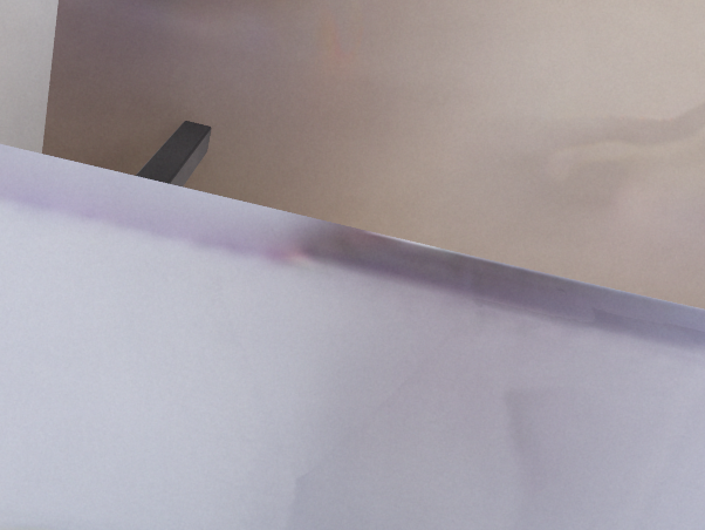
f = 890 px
Of the spot at 562,76 and the spot at 401,507, the more remote from the camera is the spot at 562,76.
Given the spot at 276,62 and the spot at 336,296, the farther one from the lens is the spot at 276,62.
Seen from the camera, the spot at 287,100 lies at a depth of 1130 millimetres.
The camera's distance to the spot at 260,20 comes out to 1096 millimetres.
